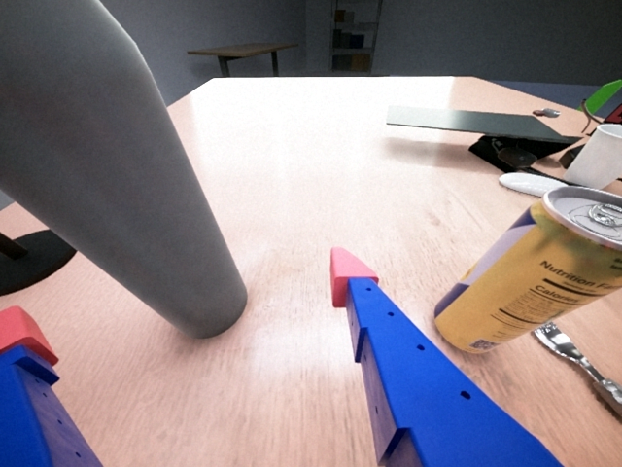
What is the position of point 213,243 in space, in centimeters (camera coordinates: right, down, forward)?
(-6.9, 0.7, 14.6)

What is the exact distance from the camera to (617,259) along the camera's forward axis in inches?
3.55

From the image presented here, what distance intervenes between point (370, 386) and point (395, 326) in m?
0.015

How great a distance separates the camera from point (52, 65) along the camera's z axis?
62 millimetres

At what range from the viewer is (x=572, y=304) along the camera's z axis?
0.368 feet

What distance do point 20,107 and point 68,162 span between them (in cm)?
1.7

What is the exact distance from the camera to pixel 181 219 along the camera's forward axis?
0.115 m

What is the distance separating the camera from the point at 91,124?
0.072 m

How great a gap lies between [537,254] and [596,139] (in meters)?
0.459

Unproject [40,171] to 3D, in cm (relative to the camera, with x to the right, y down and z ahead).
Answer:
(-9.5, -2.2, 7.2)

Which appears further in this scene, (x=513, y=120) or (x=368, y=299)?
(x=513, y=120)

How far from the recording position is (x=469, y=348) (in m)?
0.177

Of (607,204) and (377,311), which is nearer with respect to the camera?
(377,311)

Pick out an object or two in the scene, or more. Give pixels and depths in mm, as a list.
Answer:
- white computer mouse [534, 183]: 354 mm
- fork [555, 340]: 194 mm
- yellow can [563, 248]: 101 mm

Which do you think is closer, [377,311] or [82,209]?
[377,311]

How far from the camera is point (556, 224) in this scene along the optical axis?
0.102 m

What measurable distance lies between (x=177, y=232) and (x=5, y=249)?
304 mm

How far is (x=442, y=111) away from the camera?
18.10 inches
